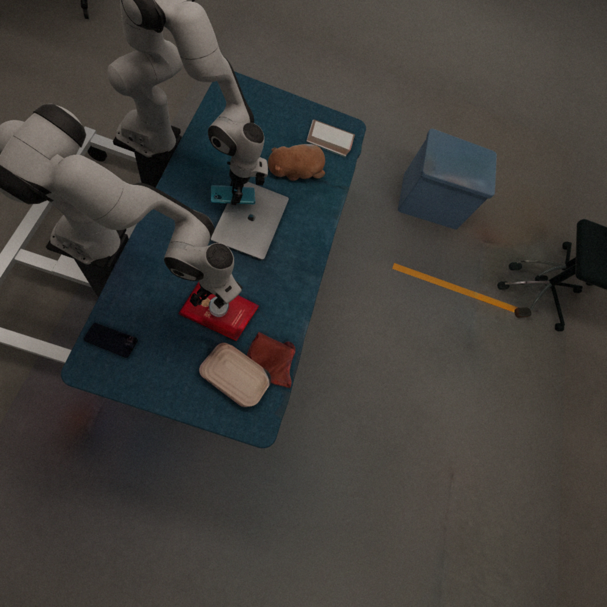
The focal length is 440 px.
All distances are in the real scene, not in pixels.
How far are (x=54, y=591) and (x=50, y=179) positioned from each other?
1.700 meters

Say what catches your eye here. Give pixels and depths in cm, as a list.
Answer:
- brown plush toy (284,160): 171.9 cm

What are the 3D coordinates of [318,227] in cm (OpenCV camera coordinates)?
(5.8, -30.5, 174.5)

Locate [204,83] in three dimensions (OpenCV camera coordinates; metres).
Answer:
(-0.642, -1.429, 2.837)

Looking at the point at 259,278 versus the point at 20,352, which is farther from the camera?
the point at 20,352

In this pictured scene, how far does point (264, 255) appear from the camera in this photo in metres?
1.635

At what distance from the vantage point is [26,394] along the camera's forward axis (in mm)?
1971

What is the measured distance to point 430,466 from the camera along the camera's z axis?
220.6cm

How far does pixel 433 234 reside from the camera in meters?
2.749

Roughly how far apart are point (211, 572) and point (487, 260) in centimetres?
228.9

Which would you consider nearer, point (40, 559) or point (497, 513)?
point (40, 559)

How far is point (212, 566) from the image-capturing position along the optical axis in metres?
1.867

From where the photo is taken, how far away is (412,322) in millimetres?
2489

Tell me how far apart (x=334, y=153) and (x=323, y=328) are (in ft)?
3.021

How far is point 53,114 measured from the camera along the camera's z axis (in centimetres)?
87.8

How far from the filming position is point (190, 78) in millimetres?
2830

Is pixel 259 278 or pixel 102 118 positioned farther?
pixel 102 118

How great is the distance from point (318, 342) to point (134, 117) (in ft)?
4.423
